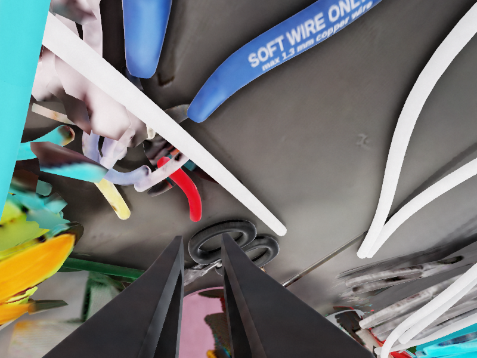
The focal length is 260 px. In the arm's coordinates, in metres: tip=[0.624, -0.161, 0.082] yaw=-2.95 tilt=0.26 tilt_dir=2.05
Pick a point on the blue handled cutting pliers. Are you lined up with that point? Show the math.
Blue handled cutting pliers: at (270, 51)
Going straight down, the gripper lands at: (198, 206)
Offset right in the image ≈ 0.025 m
Offset up in the image ≈ 0.073 m
Image right, in the arm's axes = (cos(yaw), sin(yaw)) = (cos(-2.95), sin(-2.95)) = (-0.982, -0.190)
Image up, in the arm's axes = (-sin(yaw), cos(yaw)) = (0.190, -0.982)
Move = offset right · image right + offset up · image up = 0.025 · (-0.982, -0.190) + 0.073 · (0.190, -0.982) = (-0.011, -0.076) m
New position = tip + move = (0.624, -0.161) + (-0.011, -0.076) = (0.613, -0.237) m
Length of the move = √((-0.011)² + (-0.076)²) = 0.077 m
Lined up (within 0.02 m)? 0.077 ≥ 0.02, so no
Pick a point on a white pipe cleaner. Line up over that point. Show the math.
White pipe cleaner: at (414, 342)
Going straight down, the gripper lands at: (198, 206)
Offset right in the image ≈ 0.195 m
Offset up in the image ≈ -0.167 m
Image right, in the arm's axes = (cos(yaw), sin(yaw)) = (cos(-2.95), sin(-2.95)) = (-0.982, -0.190)
Image up, in the arm's axes = (-sin(yaw), cos(yaw)) = (0.190, -0.982)
Move = offset right · image right + offset up · image up = 0.195 · (-0.982, -0.190) + (-0.167) · (0.190, -0.982) = (-0.223, 0.127) m
New position = tip + move = (0.624, -0.161) + (-0.223, 0.127) = (0.401, -0.034) m
Length of the move = √((-0.223)² + 0.127²) = 0.257 m
Lined up before moving (within 0.02 m)? 0.257 ≥ 0.02, so no
